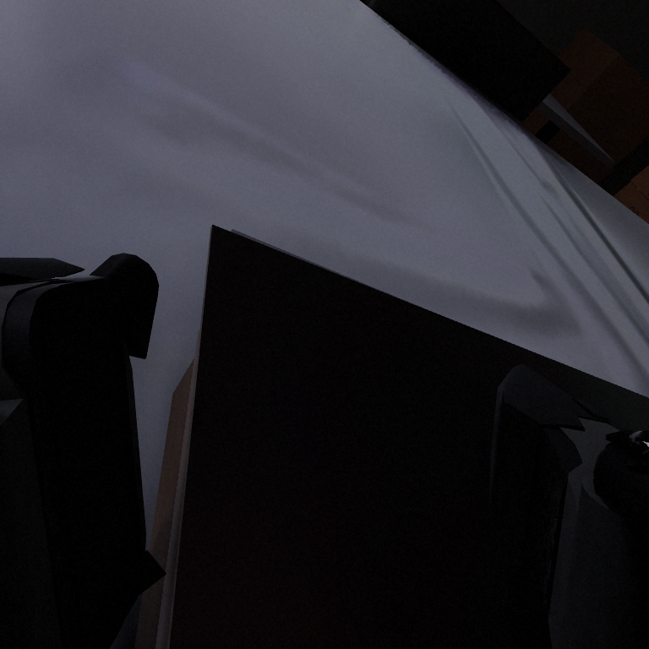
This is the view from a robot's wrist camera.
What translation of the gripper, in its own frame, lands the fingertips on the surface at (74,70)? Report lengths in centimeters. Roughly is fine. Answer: Left: 11 centimetres, up: 10 centimetres, forward: 12 centimetres
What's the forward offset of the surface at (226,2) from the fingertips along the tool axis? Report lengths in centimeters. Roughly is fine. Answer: 31 centimetres
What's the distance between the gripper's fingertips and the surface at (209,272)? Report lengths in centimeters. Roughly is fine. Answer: 4 centimetres
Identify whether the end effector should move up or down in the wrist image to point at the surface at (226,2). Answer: Up
